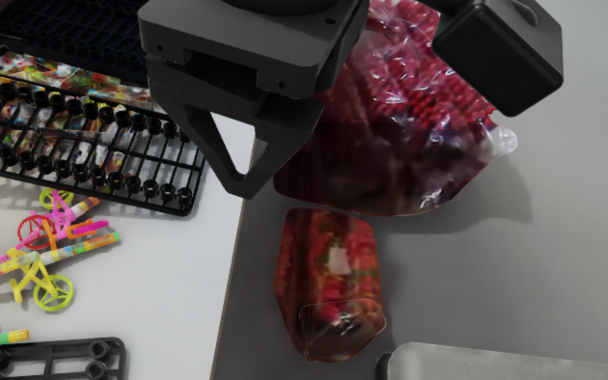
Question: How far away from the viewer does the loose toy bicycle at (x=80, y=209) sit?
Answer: 40.4 cm

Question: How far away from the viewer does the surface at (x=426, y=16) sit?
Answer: 114.0 cm

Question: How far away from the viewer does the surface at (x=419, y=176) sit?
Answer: 102.4 cm

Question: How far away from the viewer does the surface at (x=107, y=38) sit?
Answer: 50.8 cm

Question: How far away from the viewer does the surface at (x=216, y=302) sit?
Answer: 37.5 cm

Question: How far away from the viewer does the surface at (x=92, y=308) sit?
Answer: 36.5 cm

